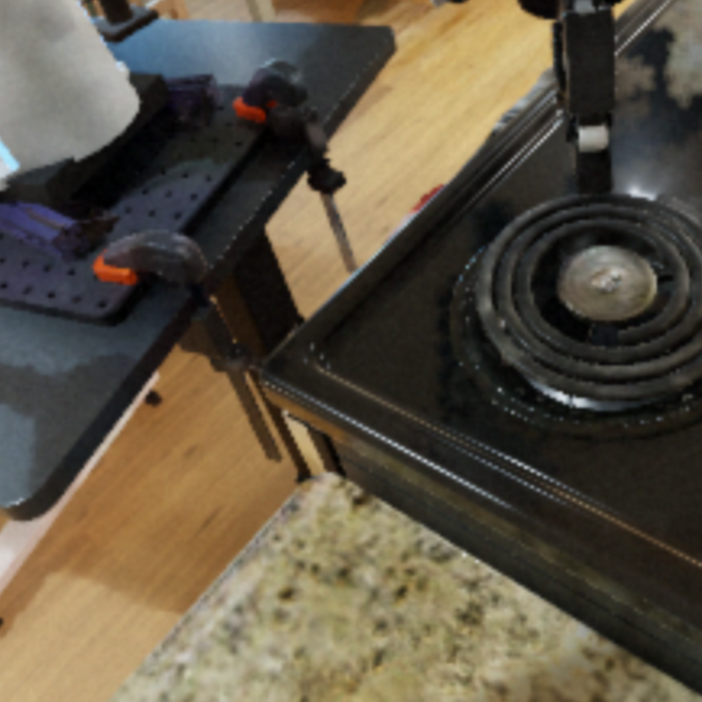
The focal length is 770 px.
Looking at this photo, what's the depth of the burner at (609, 289)? Answer in centimeters. A rough figure will do. Return JSON.
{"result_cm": 42}
Now determine: the spot at (231, 422) or the spot at (668, 66), which is farther from the camera? Return JSON.
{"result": "spot at (231, 422)"}
How far away from the viewer does the spot at (422, 134) sit? Answer in centimeters. A rough figure will do. Return JSON.
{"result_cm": 226}
How far does the camera sit from the spot at (82, 250)? Answer in centimeters. A rough figure will do. Return JSON.
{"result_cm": 64}
